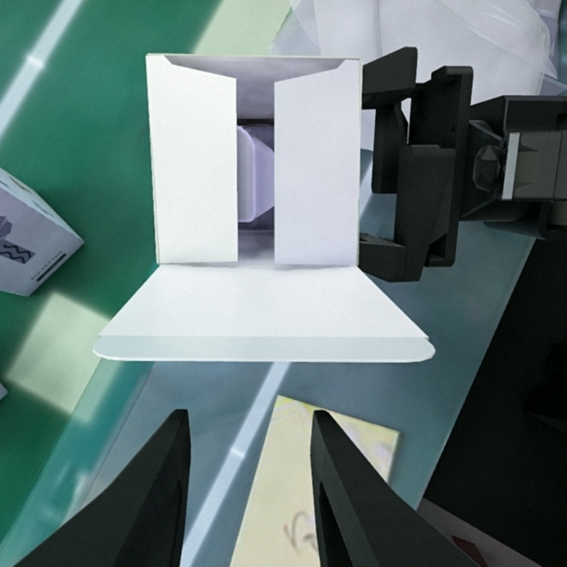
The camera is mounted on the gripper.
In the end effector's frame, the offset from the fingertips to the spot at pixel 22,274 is 18.8 cm to the left, 9.3 cm down and 25.9 cm forward.
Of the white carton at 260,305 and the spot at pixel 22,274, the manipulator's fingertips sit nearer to the white carton at 260,305.
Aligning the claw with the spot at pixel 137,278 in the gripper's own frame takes 10.3 cm to the left and 11.4 cm down.
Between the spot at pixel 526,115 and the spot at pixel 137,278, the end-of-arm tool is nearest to the spot at pixel 526,115.
